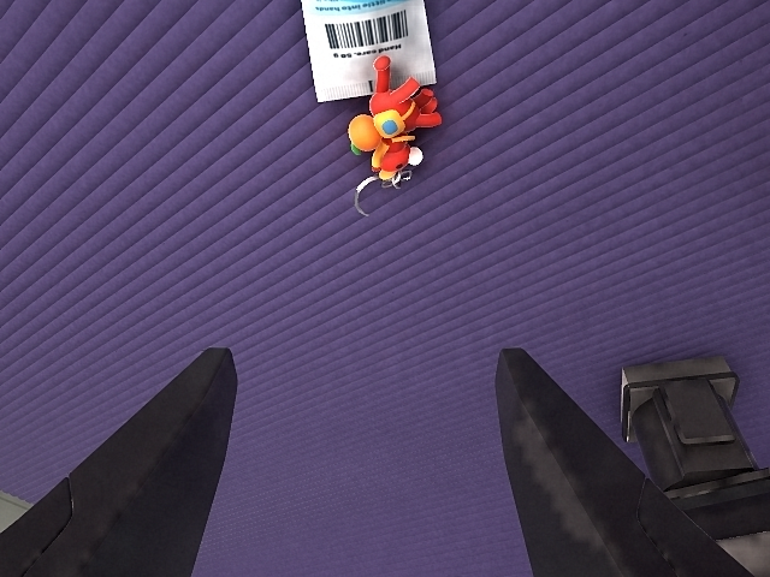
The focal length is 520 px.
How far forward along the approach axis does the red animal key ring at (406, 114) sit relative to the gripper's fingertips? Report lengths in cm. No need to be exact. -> 14
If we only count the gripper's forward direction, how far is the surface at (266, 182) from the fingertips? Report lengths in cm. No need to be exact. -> 17
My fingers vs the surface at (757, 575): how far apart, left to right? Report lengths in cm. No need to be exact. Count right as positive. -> +16
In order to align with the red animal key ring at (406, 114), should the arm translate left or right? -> right
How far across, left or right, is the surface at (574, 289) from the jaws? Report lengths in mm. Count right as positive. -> +111
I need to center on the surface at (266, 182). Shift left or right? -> left
